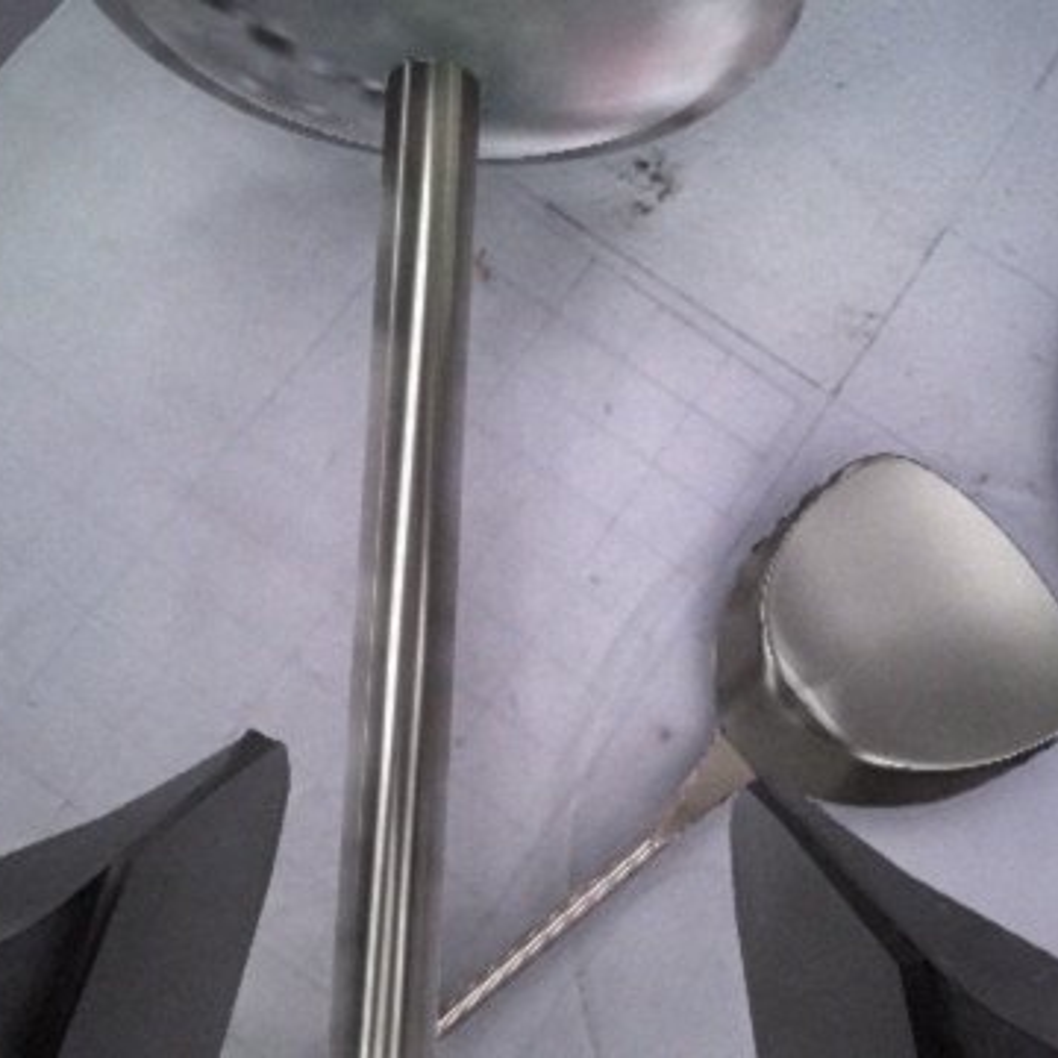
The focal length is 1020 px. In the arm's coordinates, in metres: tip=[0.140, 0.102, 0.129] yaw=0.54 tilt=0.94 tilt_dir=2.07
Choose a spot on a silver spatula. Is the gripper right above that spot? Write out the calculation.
Silver spatula: pixel (953, 692)
Going straight down, the gripper lands at: (482, 737)
Offset right in the image ≈ 0.115 m
Offset up in the image ≈ 0.020 m
Image right, in the arm's axes = (cos(yaw), sin(yaw)) = (cos(0.54), sin(0.54)) = (0.858, 0.514)
Image up, in the arm's axes = (-sin(yaw), cos(yaw)) = (-0.514, 0.858)
Move = offset right × image right + offset up × image up = 0.115 × (0.858, 0.514) + 0.020 × (-0.514, 0.858) = (0.088, 0.076) m
Target = tip + move = (0.140, 0.102) + (0.088, 0.076) = (0.228, 0.178) m
Length of the move = √(0.088² + 0.076²) = 0.116 m
Lined up (within 0.02 m)? 0.116 ≥ 0.02, so no
